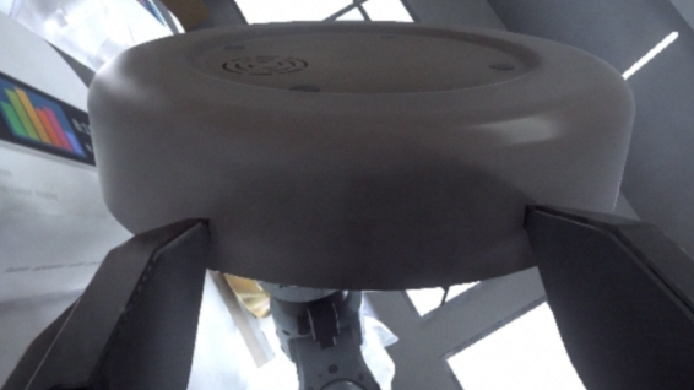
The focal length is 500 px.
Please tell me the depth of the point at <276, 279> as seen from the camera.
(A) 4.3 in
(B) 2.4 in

A

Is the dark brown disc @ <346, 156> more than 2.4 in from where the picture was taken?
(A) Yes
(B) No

A

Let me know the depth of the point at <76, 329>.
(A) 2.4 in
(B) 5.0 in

A

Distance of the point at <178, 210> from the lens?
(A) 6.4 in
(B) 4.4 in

B

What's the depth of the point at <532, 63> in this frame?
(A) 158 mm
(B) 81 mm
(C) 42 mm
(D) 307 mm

A

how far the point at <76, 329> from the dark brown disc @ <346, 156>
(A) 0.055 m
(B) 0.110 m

A

